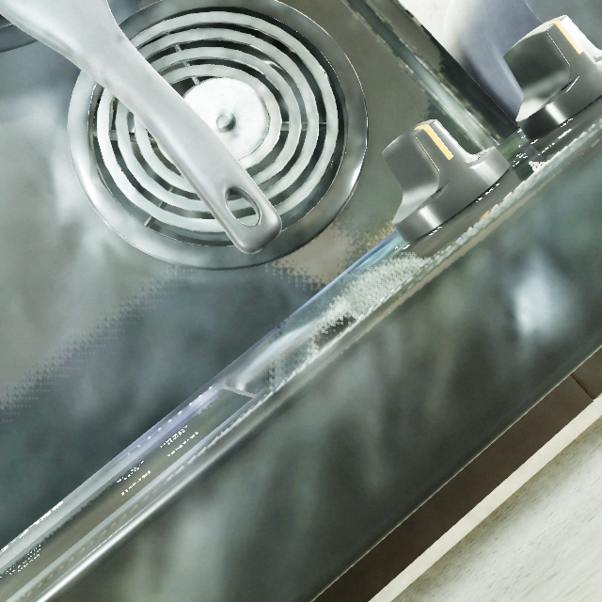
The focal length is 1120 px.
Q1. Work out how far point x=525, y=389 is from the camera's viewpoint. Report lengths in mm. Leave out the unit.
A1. 387

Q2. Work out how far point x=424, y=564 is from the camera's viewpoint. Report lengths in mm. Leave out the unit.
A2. 1054

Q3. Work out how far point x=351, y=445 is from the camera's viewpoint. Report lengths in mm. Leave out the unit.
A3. 376

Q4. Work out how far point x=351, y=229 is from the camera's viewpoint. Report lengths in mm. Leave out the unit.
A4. 696

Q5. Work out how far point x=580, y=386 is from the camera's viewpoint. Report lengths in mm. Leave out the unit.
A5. 714

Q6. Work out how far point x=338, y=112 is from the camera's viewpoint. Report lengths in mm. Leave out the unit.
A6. 719

